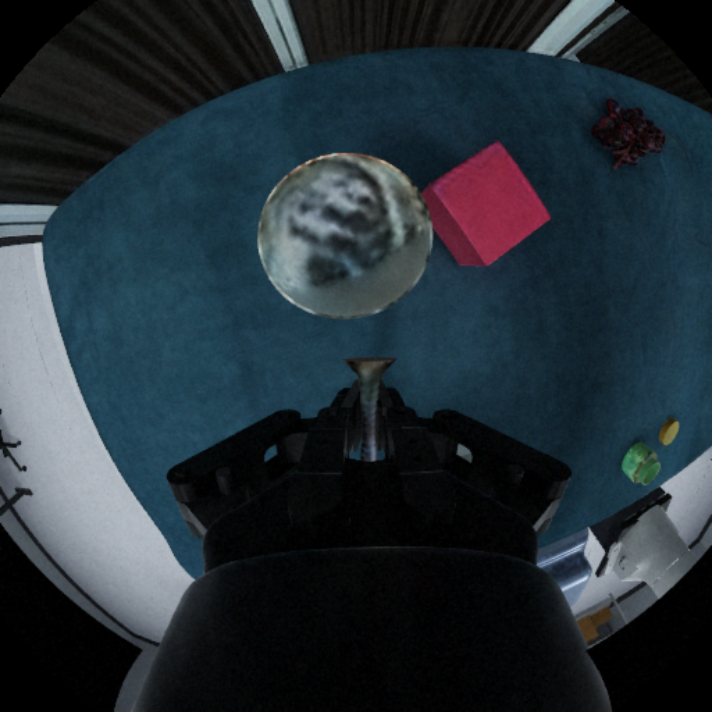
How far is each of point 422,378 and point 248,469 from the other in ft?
0.749

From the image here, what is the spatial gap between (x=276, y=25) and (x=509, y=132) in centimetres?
44.3

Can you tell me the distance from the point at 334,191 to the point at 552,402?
325 millimetres

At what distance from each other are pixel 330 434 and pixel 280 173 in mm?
253

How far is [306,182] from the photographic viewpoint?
0.395 ft

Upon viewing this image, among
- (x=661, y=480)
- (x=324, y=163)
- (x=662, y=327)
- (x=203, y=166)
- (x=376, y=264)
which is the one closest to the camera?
(x=324, y=163)

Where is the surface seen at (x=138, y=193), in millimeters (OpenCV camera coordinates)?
(-244, -181, 244)

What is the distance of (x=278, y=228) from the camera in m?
0.126

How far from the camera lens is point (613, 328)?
0.272 meters

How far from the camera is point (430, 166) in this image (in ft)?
0.774

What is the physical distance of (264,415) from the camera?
1.032ft

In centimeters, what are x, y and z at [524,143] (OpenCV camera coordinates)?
(17.1, -21.5, 22.0)

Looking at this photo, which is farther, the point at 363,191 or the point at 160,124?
the point at 160,124

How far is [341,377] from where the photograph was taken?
29.9 centimetres

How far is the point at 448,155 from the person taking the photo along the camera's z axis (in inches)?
9.11

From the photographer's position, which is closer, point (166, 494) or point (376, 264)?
point (376, 264)

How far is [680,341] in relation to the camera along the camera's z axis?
0.884 ft
